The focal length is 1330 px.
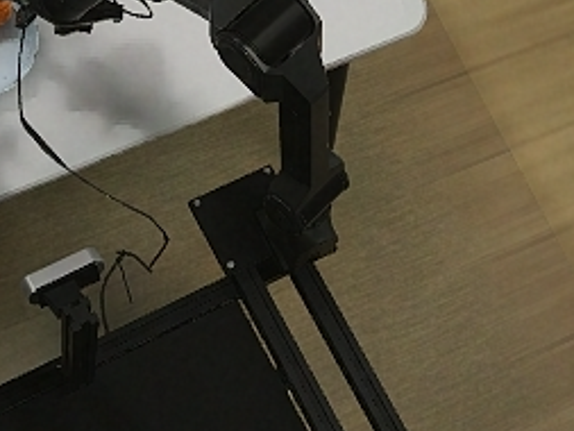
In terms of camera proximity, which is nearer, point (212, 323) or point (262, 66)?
point (262, 66)

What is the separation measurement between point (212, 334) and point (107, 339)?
13.2cm

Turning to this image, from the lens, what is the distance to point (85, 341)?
146.6 centimetres

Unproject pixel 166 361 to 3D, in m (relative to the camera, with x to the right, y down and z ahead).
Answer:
(-0.152, 0.185, 1.694)

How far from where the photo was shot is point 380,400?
1.700 metres

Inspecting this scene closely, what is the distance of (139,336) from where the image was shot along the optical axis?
5.594 ft

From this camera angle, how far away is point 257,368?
1.709m

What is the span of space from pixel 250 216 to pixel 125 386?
0.269 metres

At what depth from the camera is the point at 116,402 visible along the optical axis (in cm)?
166.8

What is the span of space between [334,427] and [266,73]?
1.769 feet

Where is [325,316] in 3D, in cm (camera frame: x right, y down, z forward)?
(5.0, 13.0, 172.0)

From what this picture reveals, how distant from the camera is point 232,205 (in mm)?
1739

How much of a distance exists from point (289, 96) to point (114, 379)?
19.55 inches

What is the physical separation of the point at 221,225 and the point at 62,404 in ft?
0.984

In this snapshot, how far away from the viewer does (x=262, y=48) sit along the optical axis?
4.364ft

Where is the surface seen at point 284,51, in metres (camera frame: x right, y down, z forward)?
(-0.002, -0.168, 1.353)

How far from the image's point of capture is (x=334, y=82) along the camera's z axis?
6.830 feet

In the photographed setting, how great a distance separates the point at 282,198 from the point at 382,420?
33.9 cm

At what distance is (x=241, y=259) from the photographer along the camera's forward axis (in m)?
1.716
